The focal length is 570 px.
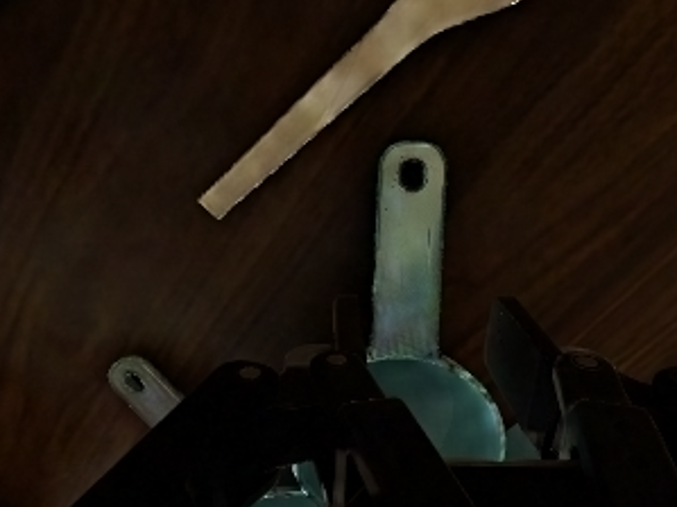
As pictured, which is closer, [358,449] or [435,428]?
[358,449]

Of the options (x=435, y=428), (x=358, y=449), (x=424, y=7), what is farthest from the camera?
(x=435, y=428)

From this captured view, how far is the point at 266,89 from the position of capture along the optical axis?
0.618 feet

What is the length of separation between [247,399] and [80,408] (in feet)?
0.593

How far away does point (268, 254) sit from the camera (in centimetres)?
21.6

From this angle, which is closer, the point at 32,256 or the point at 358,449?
the point at 358,449

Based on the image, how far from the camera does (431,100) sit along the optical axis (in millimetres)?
192

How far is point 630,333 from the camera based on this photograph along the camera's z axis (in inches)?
9.35

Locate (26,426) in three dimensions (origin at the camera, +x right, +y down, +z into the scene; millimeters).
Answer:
(-146, 81, 253)

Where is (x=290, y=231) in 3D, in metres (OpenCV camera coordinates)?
(-0.018, -0.007, 0.212)

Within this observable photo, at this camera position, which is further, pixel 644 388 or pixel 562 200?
pixel 562 200

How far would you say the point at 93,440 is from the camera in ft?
0.847

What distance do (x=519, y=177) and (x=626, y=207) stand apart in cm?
4.2

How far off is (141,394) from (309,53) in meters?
0.150

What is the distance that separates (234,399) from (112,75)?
0.127 m

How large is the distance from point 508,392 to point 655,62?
0.385 feet

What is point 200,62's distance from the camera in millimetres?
184

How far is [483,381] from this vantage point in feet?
0.812

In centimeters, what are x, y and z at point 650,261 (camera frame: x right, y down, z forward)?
(11.8, 0.4, 22.2)

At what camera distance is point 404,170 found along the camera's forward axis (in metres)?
0.202

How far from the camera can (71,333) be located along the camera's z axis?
23.0 cm

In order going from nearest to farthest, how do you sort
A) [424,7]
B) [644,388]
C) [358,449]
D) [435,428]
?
[358,449], [644,388], [424,7], [435,428]

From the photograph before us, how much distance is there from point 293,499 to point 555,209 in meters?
0.184
